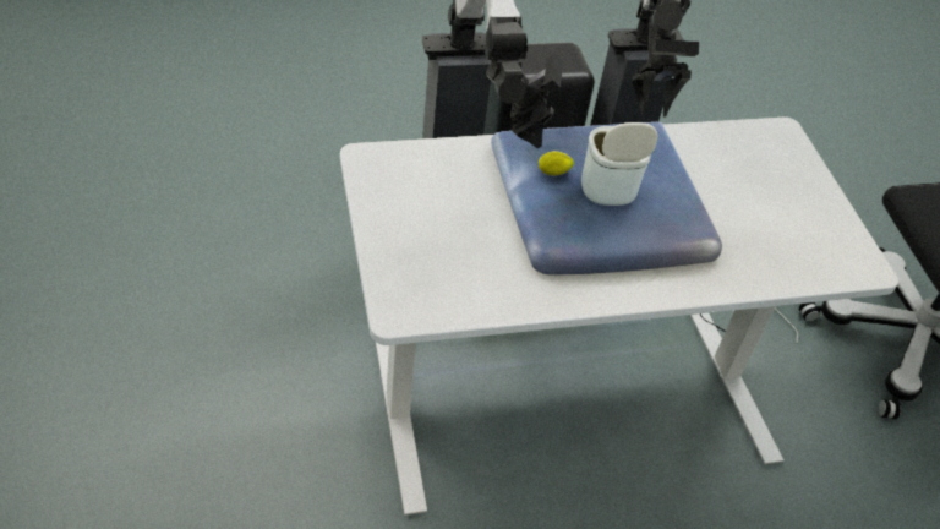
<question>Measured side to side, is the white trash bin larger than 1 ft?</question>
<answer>no</answer>
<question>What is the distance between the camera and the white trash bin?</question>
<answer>7.0 ft</answer>
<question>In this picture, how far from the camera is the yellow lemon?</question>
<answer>7.4 ft</answer>
